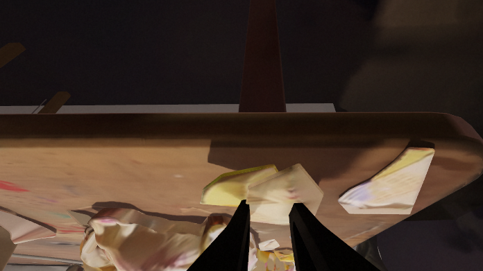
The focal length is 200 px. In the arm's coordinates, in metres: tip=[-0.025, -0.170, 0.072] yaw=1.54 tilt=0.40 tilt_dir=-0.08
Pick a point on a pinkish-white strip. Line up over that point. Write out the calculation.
Pinkish-white strip: at (23, 227)
Where the gripper would land: (269, 178)
Gap right in the image ≈ -0.251 m
Gap up in the image ≈ -0.100 m
Image right, in the arm's axes = (cos(yaw), sin(yaw)) = (cos(1.54), sin(1.54)) = (0.031, 1.000)
Image up, in the arm's axes = (-sin(yaw), cos(yaw)) = (-1.000, 0.031)
Move = gap right × image right + gap up × image up = -0.251 × (0.031, 1.000) + (-0.100) × (-1.000, 0.031) = (0.092, -0.254) m
Goal = tip + move = (-0.025, -0.170) + (0.092, -0.254) = (0.067, -0.424) m
Distance to move = √(0.092² + (-0.254)²) = 0.270 m
Already lined up (within 0.02 m)? 0.270 ≥ 0.02, so no
